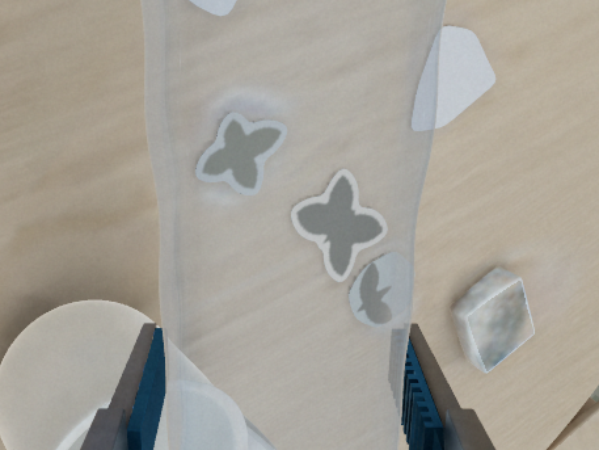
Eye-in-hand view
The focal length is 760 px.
For this image, determine the depth of the small grey box at (501, 324). Around 54.8 cm.
If I'm looking through this camera, how far away is the spot at (531, 186)? The spot at (531, 186) sits about 54.0 cm away.
Compute the depth of the spot at (526, 20) in camera coordinates. The camera is 47.5 cm from the spot at (526, 20).
Estimate depth: the spot at (50, 287). Around 36.0 cm.
What's the camera depth reading for the spot at (555, 423)? 68.9 cm, roughly.
Give me the range from the camera to the spot at (553, 249). Depth: 58.5 cm.
I need to know which is nearer the camera, the spot at (38, 411) or the spot at (496, 385). The spot at (38, 411) sits closer.
